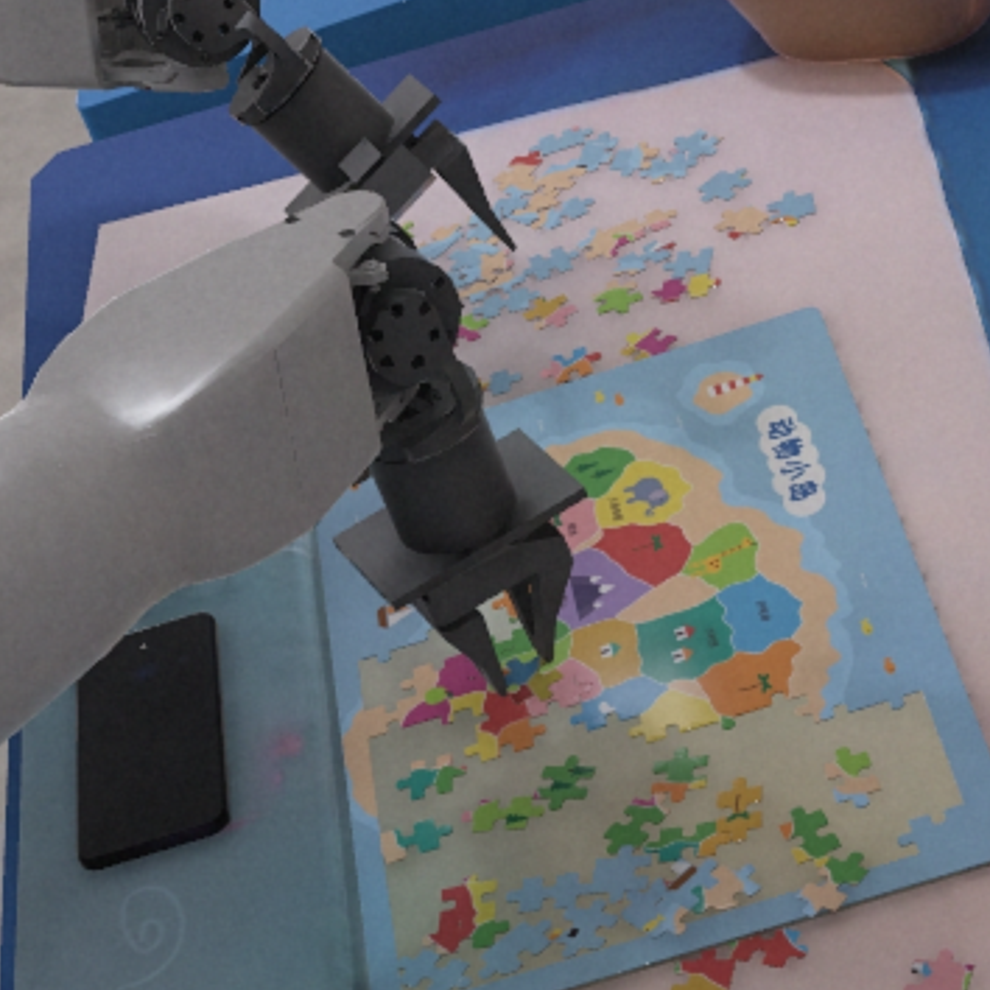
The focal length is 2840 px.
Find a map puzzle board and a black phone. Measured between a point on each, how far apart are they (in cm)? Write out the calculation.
Map puzzle board: at (770, 518), depth ≈ 145.7 cm
Black phone: at (130, 795), depth ≈ 139.9 cm
Difference across the image ≈ 34.8 cm
Depth difference = 145.7 - 139.9 = 5.8 cm
Distance = sqrt(difference across the image^2 + depth difference^2) = sqrt(34.8^2 + 5.8^2) = 35.3 cm
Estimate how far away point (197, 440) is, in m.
1.085
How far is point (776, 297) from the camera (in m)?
1.609
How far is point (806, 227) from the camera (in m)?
1.653
